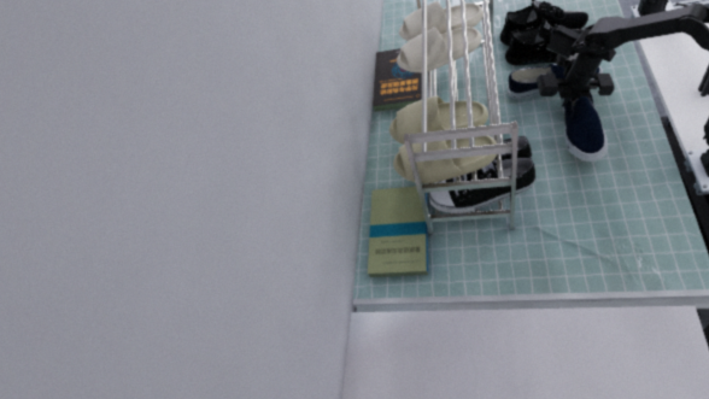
nearest pick (the black sneaker at pixel (522, 51), the spot at pixel (515, 334))	spot at pixel (515, 334)
depth at the spot at pixel (82, 380) (centimetres)	43.0
depth margin the metal shoe rack at pixel (455, 133) over the spot at pixel (171, 11) (centimetres)	36.8
more distant of the spot at pixel (214, 170) / the spot at pixel (427, 169)	spot at pixel (427, 169)
depth of the spot at pixel (393, 294) (centimetres)	124.2
the spot at pixel (229, 152) depth from viewpoint (centimetres)	69.9
the metal shoe rack at pixel (455, 133) to the black sneaker at pixel (522, 51) dist (centimetres)	72.1
